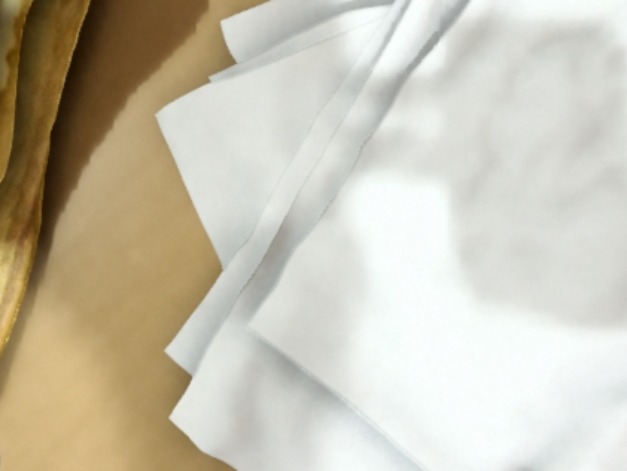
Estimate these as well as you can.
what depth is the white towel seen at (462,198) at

210 mm.

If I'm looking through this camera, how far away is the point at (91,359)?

235 mm.

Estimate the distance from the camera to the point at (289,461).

215 mm.

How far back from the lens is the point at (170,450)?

232 mm.

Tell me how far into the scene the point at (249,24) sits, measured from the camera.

226 mm.

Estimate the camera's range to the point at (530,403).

203 mm.

